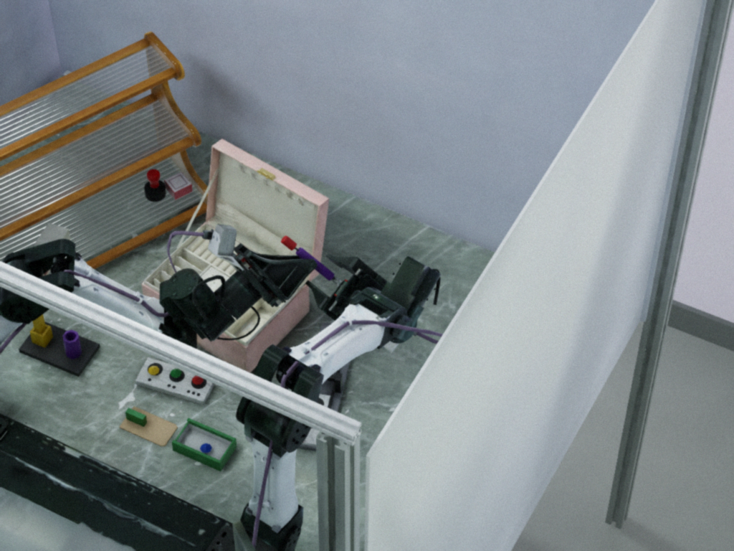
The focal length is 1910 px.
**Question:** what is distance of the point at x=105, y=256 to the camera
**Answer:** 3.34 m

**Question:** The point at x=178, y=21 — depth?
**Answer:** 3.39 m

**Question:** Estimate how far the point at x=247, y=305 lies from the point at x=399, y=393 in the physical scene.
**Answer:** 0.36 m

**Question:** Which is the more faraway one, the point at x=588, y=32 or the point at x=16, y=280?
**Answer:** the point at x=588, y=32

**Question:** What's the distance to the point at x=399, y=393 from the camera position?
**Answer:** 3.20 m

**Question:** Need depth of the point at x=247, y=305 from the camera.
**Answer:** 2.98 m

**Question:** Along the viewing direction, how far away is the point at x=244, y=346?
**Answer:** 3.16 m

